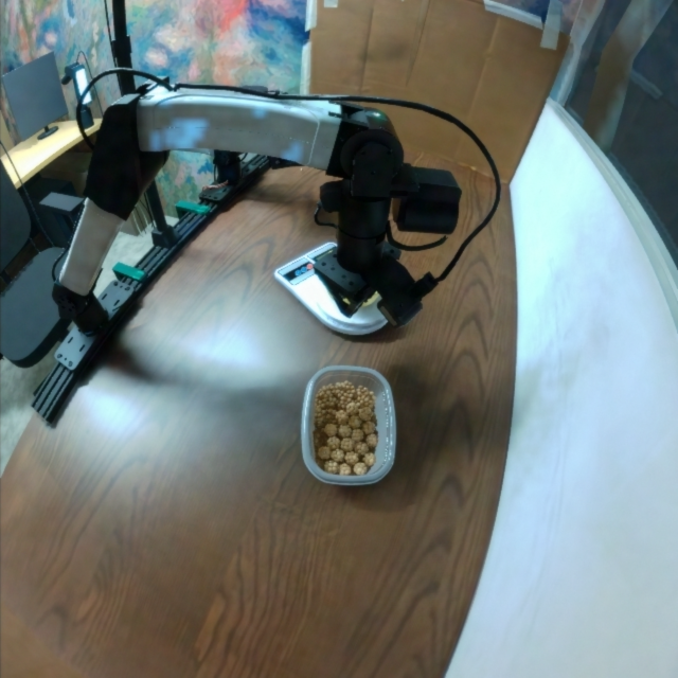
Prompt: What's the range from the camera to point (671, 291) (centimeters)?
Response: 21.8 centimetres.

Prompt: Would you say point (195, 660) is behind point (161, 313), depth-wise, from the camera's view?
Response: No.

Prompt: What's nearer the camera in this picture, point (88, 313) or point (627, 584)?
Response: Point (627, 584).

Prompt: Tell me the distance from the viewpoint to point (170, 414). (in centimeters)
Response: 47.2 centimetres.

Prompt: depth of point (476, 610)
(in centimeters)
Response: 33.8 centimetres.

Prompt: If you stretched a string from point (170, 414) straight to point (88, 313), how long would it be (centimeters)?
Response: 22.9 centimetres.

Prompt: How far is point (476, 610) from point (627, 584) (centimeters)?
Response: 26.7 centimetres.

